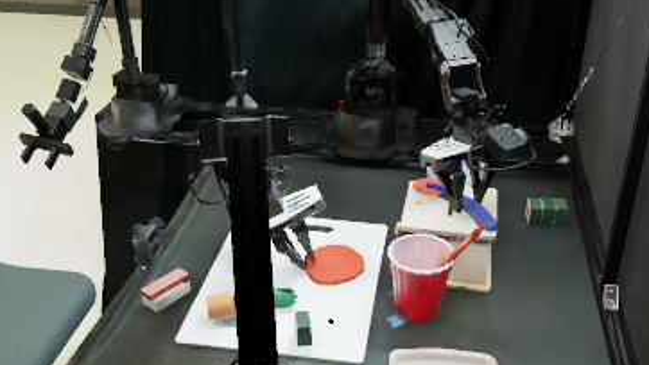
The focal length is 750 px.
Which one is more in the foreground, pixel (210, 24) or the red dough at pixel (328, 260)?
The red dough at pixel (328, 260).

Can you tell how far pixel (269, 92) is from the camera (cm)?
178 cm.

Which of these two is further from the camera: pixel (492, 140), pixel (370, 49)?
Pixel (370, 49).

